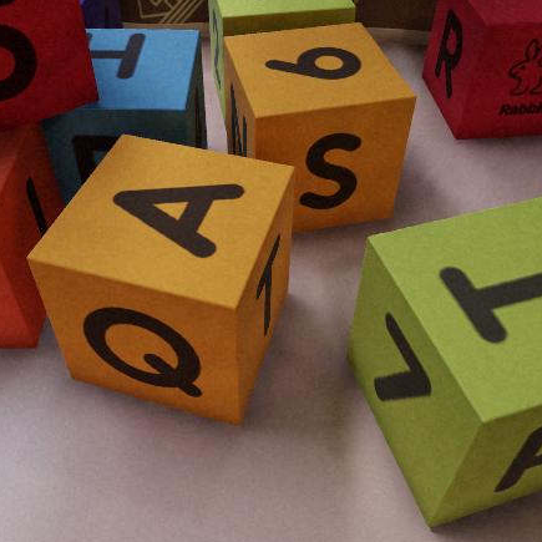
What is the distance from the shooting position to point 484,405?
117 mm

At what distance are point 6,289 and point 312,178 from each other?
9.7 centimetres

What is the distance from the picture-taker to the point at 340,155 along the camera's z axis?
0.196m

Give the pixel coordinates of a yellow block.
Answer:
(300,109)

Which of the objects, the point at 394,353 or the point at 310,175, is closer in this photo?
the point at 394,353

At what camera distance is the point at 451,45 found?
0.822 feet

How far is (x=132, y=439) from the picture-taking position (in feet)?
0.542

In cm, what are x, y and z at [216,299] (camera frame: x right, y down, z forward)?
(-1.2, 0.6, 13.2)

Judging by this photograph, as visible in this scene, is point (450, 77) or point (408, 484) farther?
point (450, 77)

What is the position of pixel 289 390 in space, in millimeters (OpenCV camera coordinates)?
(5, 33, 176)

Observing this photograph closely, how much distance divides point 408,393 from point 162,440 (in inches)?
2.57

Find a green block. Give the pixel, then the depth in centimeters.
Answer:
(502,354), 12.4 centimeters

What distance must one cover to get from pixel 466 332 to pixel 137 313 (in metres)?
0.071

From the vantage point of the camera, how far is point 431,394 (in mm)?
132

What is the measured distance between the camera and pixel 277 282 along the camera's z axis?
17.5cm

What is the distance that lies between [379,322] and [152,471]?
6.8 cm

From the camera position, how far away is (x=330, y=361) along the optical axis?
183 mm

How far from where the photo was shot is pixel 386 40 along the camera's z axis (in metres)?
0.309

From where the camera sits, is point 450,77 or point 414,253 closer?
point 414,253
